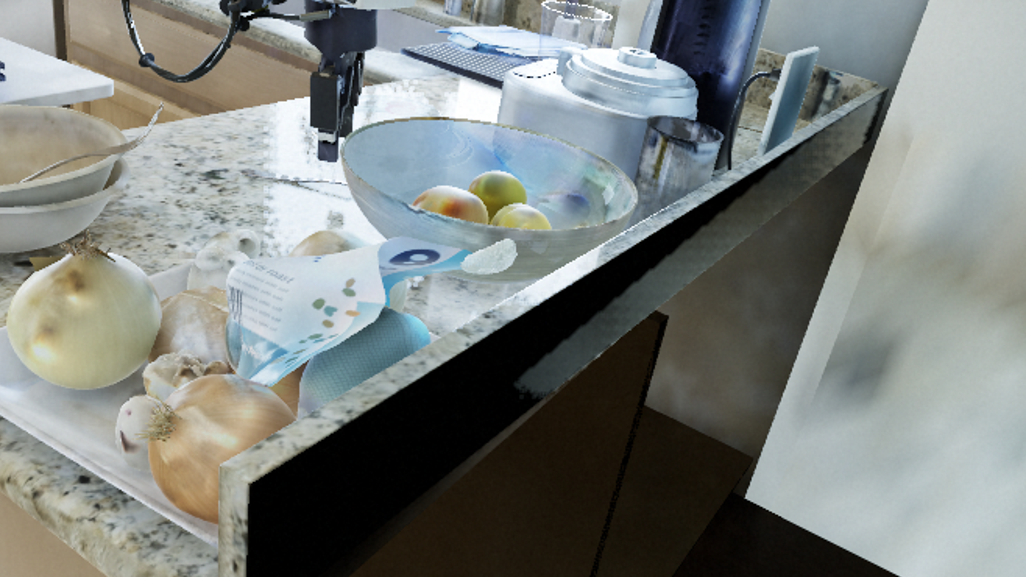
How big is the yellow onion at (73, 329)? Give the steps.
Physical span ≈ 9.2 cm
Endpoints: (40, 377), (124, 257)
Span in the image = √((124 − 40)² + (377 − 257)²) = 146 px
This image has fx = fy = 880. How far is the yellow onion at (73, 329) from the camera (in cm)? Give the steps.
Distance from the camera = focal length × physical span ÷ span in the image = 880 × 9.2 ÷ 146 = 55.5 cm
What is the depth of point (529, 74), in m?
1.117
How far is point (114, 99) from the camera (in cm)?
187.0
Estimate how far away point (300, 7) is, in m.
2.145
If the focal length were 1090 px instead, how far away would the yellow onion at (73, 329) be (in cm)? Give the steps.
Distance from the camera = focal length × physical span ÷ span in the image = 1090 × 9.2 ÷ 146 = 68.7 cm
